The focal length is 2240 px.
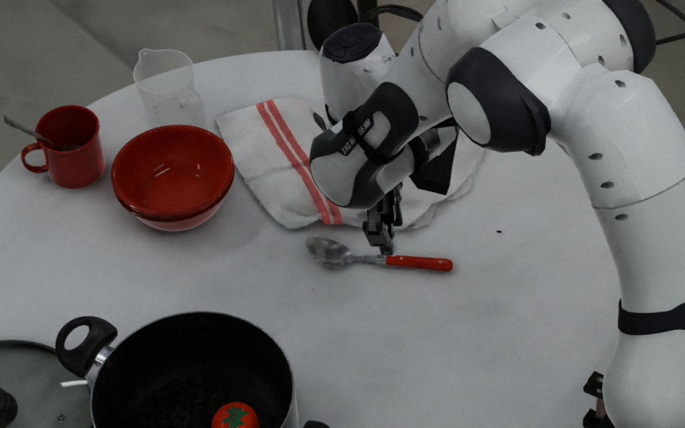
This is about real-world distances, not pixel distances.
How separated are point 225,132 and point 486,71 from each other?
99.1 centimetres

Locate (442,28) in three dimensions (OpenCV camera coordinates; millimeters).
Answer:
(100, -185, 2231)

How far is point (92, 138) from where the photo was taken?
2966mm

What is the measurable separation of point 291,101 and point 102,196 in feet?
0.962

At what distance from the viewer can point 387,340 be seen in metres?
2.815

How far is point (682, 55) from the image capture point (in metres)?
4.087

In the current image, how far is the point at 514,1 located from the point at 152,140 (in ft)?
2.952

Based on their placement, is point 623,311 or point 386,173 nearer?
point 623,311

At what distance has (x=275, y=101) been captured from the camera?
3075 millimetres

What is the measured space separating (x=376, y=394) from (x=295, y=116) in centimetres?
47.7

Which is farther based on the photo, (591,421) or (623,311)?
(591,421)

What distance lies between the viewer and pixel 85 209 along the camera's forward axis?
2.995 metres

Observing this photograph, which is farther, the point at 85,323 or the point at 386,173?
the point at 85,323

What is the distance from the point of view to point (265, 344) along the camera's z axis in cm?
272.4

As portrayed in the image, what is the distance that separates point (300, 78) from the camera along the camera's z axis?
3.119 m

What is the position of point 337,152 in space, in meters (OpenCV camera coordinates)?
(-0.006, -0.067, 2.459)

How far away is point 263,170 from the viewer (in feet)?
9.861

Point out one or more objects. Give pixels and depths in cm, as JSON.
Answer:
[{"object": "red mug", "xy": [67, 174], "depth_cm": 299.4}, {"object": "utensil", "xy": [33, 134], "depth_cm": 296.8}, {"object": "clear plastic cup", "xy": [156, 87], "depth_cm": 309.6}, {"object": "small spoon", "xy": [331, 250], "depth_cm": 290.8}, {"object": "black pot", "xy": [211, 350], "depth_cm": 278.6}]
